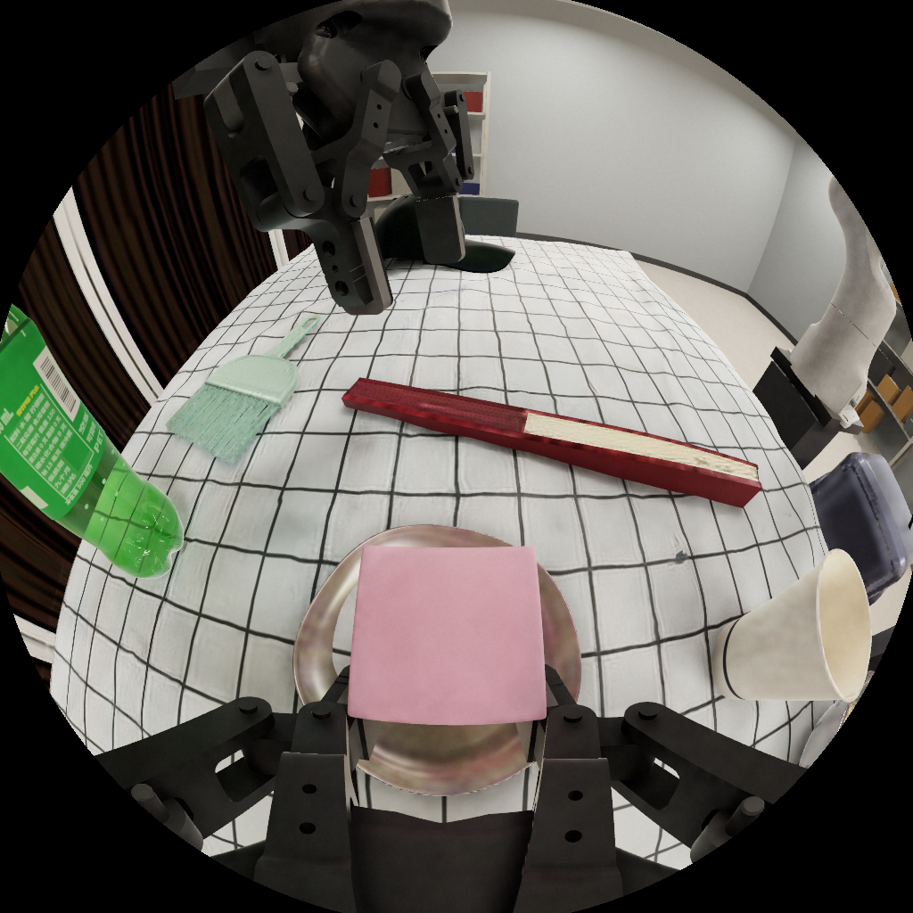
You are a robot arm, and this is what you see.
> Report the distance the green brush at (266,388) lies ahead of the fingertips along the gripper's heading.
Approx. 12.6cm.
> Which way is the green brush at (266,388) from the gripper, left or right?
Left.
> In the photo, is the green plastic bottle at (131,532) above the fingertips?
Yes.
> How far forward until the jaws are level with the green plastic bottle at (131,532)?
Approx. 1.5cm.
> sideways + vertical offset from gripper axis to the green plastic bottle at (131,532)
Left: 18.0cm, up: 3.8cm.
